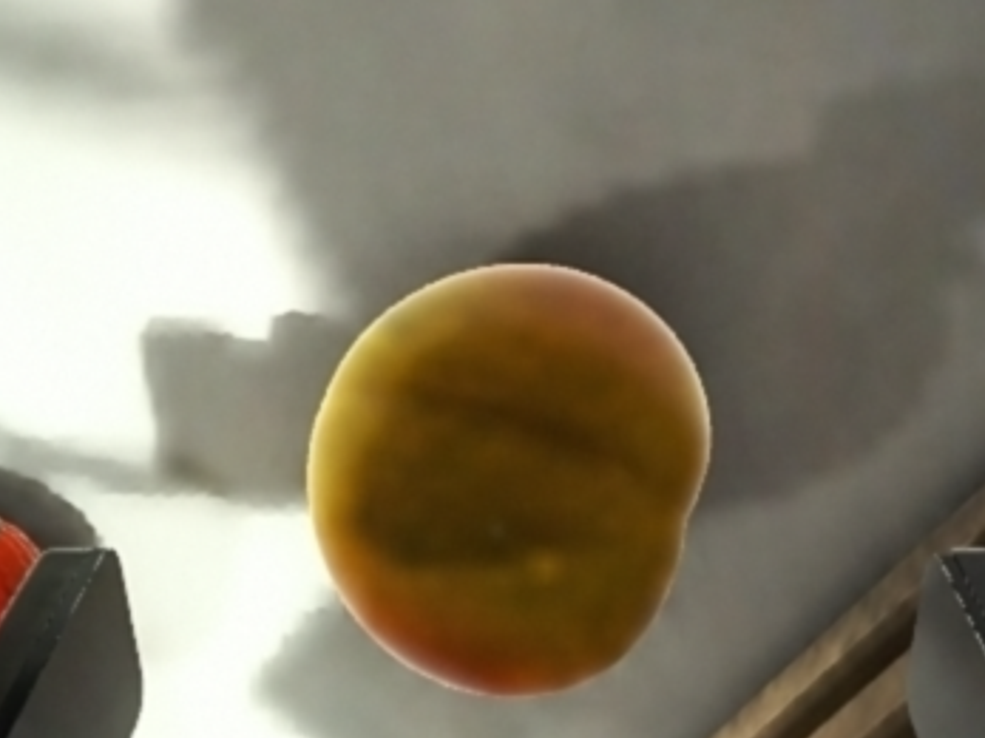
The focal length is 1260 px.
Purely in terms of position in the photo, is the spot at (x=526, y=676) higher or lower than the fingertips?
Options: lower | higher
lower
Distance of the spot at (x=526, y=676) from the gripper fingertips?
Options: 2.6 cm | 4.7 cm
2.6 cm
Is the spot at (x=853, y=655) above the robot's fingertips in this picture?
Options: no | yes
no
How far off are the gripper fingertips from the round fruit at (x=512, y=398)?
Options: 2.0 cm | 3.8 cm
2.0 cm
